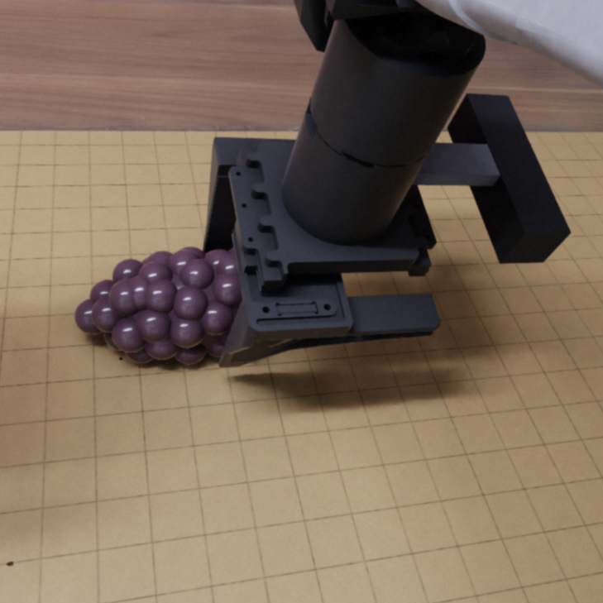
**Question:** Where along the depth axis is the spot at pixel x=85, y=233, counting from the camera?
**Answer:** Close to 0.473 m.

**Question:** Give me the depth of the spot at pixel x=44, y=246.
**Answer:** Its depth is about 0.459 m.

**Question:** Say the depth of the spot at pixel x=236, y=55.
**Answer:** Maybe 0.678 m.

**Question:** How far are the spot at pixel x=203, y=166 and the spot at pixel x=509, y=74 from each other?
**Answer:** Straight line: 0.381 m.

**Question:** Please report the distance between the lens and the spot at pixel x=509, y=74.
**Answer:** That's 0.736 m.

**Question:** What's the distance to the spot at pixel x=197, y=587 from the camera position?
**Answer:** About 0.322 m from the camera.

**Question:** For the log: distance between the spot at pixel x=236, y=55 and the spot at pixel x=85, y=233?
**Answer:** About 0.295 m apart.

